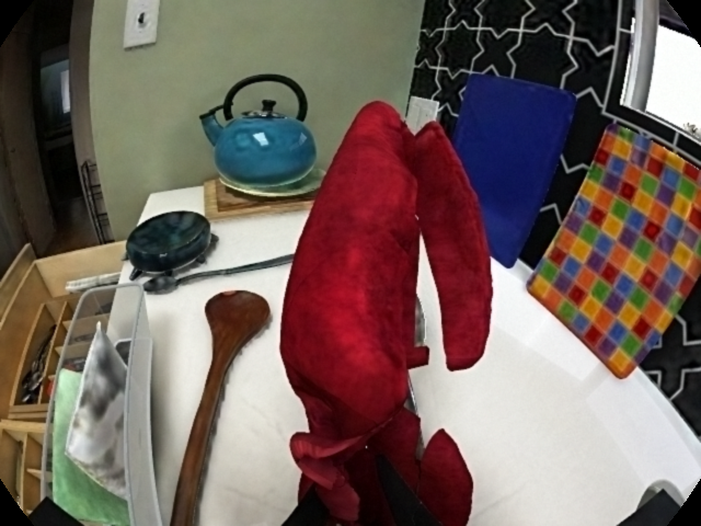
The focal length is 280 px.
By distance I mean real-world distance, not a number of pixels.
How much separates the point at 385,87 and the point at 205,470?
0.788 metres

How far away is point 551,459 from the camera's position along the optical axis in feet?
0.567

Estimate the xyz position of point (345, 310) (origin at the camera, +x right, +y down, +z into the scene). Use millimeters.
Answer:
(-2, 16, 96)

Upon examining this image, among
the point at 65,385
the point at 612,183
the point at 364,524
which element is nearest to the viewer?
the point at 364,524

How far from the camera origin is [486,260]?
11.6 centimetres

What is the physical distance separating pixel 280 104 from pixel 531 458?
2.360 ft

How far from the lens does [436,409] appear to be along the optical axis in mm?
224

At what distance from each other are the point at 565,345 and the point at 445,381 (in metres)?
0.210

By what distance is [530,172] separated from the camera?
0.377 metres

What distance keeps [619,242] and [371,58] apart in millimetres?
639

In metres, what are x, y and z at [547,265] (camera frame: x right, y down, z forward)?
(0.303, 0.004, 0.365)

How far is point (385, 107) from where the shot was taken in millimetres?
150

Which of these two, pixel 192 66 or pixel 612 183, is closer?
pixel 612 183

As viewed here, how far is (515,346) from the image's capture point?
0.295 meters

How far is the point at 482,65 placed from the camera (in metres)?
0.441

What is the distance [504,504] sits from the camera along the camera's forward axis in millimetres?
144

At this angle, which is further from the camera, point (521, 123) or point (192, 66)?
point (192, 66)

